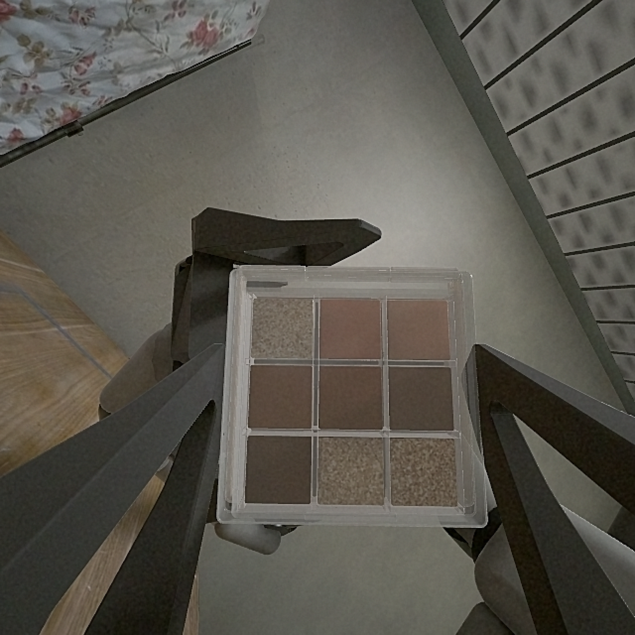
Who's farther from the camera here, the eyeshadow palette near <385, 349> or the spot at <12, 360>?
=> The spot at <12, 360>.
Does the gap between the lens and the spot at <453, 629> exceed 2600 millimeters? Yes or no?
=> No.
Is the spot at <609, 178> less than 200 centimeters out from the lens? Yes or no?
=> Yes.
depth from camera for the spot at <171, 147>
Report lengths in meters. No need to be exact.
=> ~0.88 meters.
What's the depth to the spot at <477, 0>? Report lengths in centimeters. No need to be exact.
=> ~103 centimeters.
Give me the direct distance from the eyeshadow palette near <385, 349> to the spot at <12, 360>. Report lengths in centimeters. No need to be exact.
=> ~52 centimeters.
